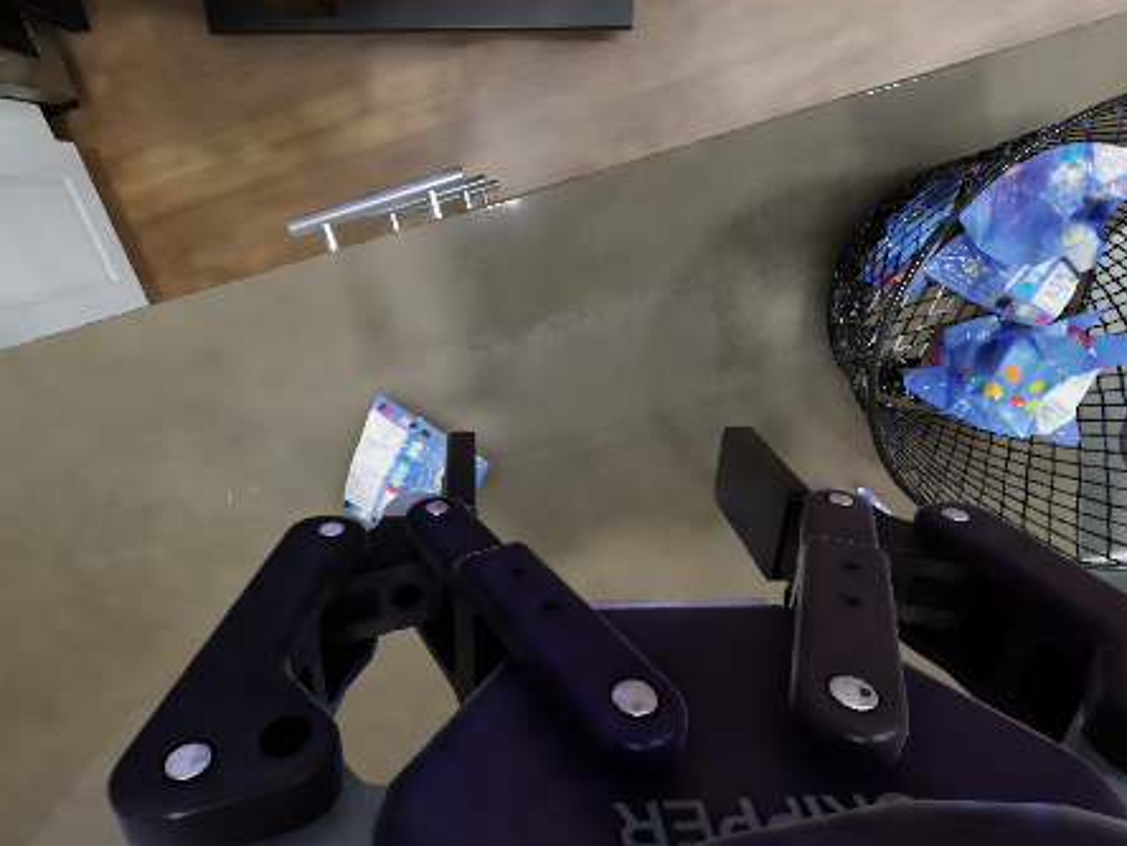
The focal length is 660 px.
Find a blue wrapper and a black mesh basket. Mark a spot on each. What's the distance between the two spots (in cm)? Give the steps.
Blue wrapper: at (1082, 184), depth ≈ 27.1 cm
Black mesh basket: at (871, 374), depth ≈ 24.3 cm
Difference in the image plane ≈ 13.1 cm
Depth difference = 27.1 - 24.3 = 2.8 cm
Distance = √(difference in the image plane² + depth difference²) = √(13.1² + 2.8²) = 13.4 cm
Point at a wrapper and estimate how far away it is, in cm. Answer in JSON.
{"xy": [1019, 374], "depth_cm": 29.9}
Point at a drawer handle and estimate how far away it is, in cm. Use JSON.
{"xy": [318, 219], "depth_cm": 44.5}
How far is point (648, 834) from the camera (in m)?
0.07
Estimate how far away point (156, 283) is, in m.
1.25
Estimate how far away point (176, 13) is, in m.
1.09
